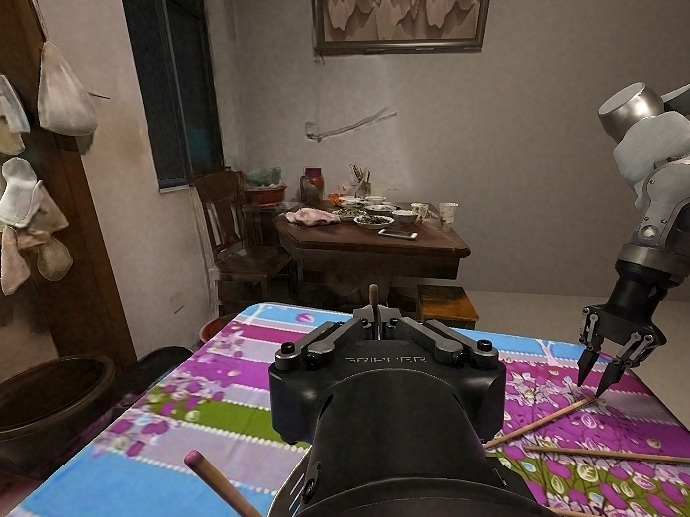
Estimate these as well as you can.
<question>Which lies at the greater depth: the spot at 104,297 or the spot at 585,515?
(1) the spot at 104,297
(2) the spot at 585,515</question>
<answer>1</answer>
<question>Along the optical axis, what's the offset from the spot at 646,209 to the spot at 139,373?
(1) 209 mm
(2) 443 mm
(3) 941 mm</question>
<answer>3</answer>
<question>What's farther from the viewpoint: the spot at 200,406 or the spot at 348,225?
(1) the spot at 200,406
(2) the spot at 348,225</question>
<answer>2</answer>
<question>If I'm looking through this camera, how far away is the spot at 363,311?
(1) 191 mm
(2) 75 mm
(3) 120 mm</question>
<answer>1</answer>
